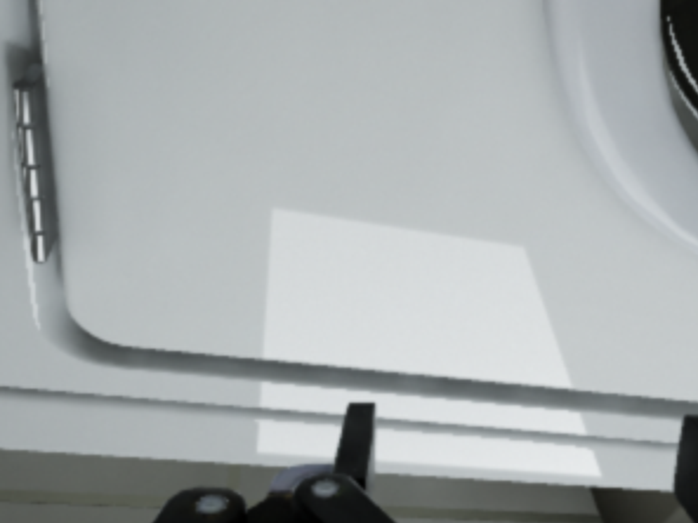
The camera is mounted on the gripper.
how much farther is the point at (93, 288) compared to the point at (234, 71)
(a) 0.053 m (b) 0.083 m

a

Give me the range from the camera to the point at (15, 420).
(a) 0.667 m (b) 0.449 m (c) 0.302 m (d) 0.203 m

c

In three-dimensional space, how far apart are the point at (649, 361) and the point at (371, 201)?
(a) 0.306 m (b) 0.163 m

b

